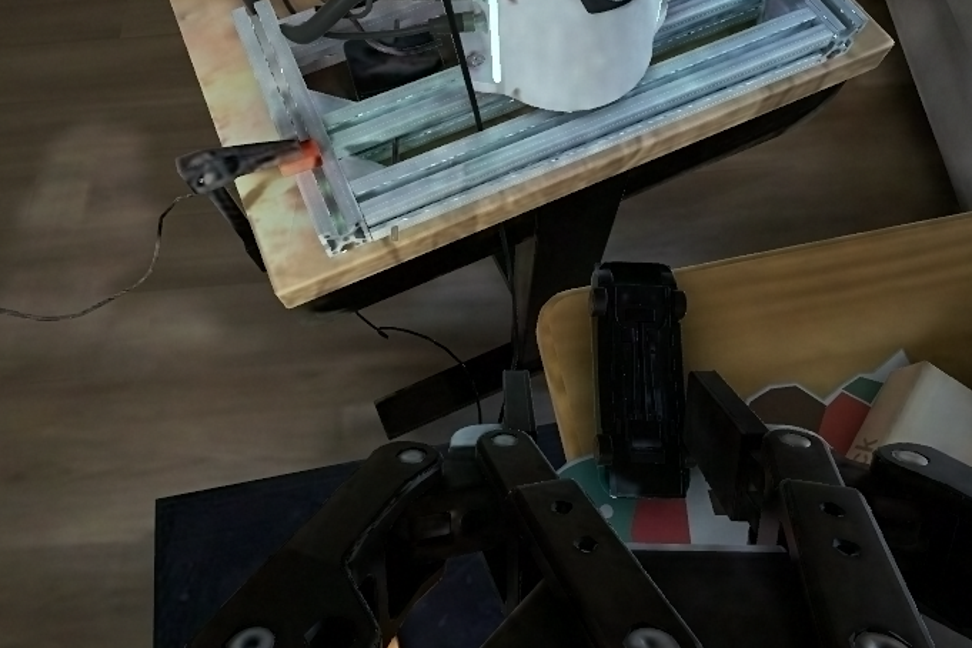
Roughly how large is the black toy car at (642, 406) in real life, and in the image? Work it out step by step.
Physical span ≈ 6.8 cm
Edge pixels: (638, 262), (645, 499)
Span in the image = √((645 − 638)² + (499 − 262)²) = 237 px
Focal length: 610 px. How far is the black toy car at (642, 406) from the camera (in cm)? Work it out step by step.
Distance from the camera = focal length × physical span ÷ span in the image = 610 × 6.8 ÷ 237 = 17.5 cm
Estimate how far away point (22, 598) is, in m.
1.063
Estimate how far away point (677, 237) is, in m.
1.268
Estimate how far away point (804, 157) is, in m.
1.327
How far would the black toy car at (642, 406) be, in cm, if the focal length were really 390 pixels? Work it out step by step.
Distance from the camera = focal length × physical span ÷ span in the image = 390 × 6.8 ÷ 237 = 11.2 cm
